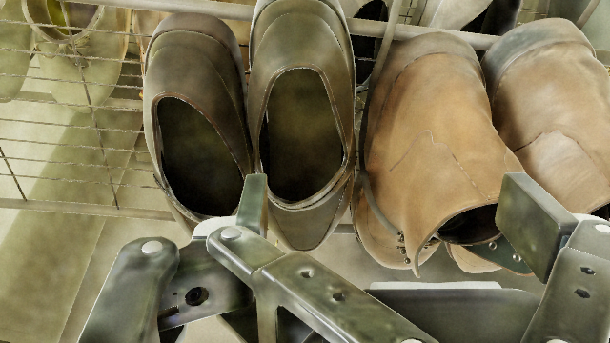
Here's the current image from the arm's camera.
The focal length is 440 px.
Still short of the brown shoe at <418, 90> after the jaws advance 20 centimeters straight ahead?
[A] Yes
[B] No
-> [B] No
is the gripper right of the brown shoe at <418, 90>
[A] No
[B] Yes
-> [A] No
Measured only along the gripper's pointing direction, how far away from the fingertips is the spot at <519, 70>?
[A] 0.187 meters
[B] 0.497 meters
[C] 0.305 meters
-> [A] 0.187 meters
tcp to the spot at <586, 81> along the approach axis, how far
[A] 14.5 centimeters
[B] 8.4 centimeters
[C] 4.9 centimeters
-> [A] 14.5 centimeters
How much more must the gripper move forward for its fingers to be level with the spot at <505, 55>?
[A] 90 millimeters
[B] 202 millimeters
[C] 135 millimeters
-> [B] 202 millimeters
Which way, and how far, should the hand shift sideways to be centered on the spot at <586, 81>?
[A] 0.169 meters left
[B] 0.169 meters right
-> [B] 0.169 meters right
